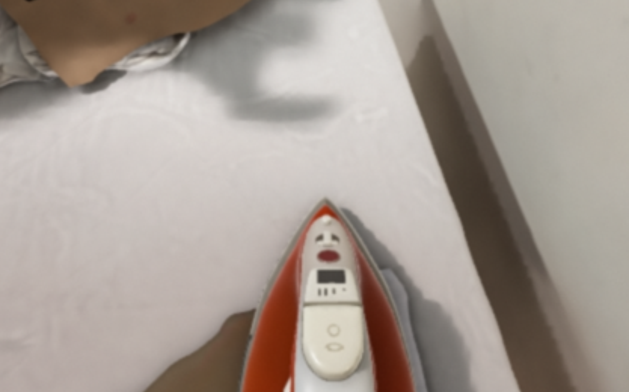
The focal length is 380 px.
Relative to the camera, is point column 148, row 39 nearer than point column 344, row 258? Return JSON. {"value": false}
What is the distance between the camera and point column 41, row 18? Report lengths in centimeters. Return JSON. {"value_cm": 34.1}
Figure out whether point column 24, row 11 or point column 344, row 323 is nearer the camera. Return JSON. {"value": "point column 344, row 323"}
